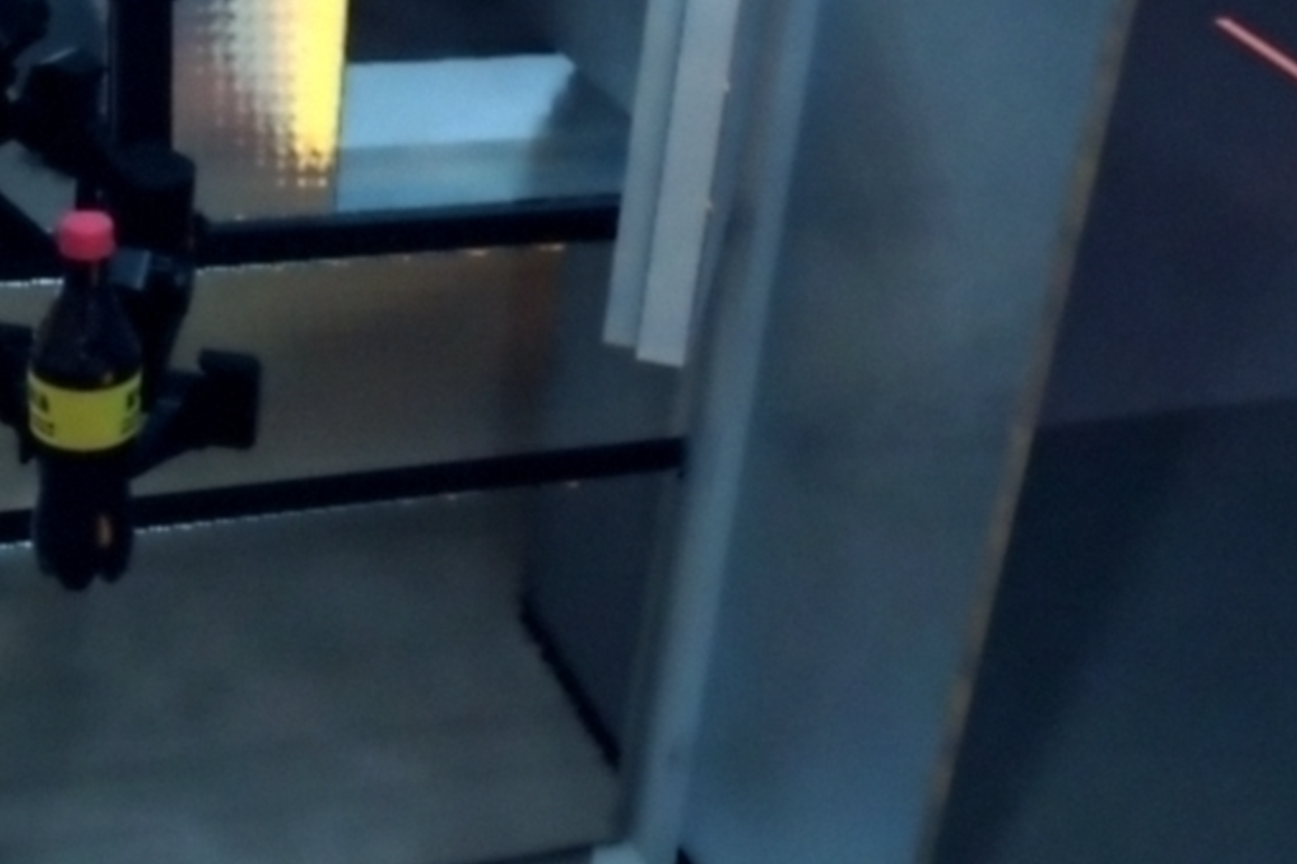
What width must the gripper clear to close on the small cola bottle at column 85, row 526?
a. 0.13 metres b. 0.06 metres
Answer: b
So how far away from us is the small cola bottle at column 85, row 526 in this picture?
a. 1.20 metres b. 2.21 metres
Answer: a
